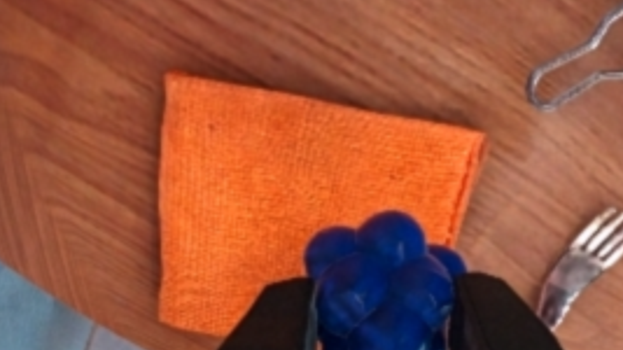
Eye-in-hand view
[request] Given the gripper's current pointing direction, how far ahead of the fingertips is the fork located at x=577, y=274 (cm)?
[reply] 5.7 cm.
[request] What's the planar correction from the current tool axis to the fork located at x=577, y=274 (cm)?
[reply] Right 8.3 cm, down 3.4 cm.
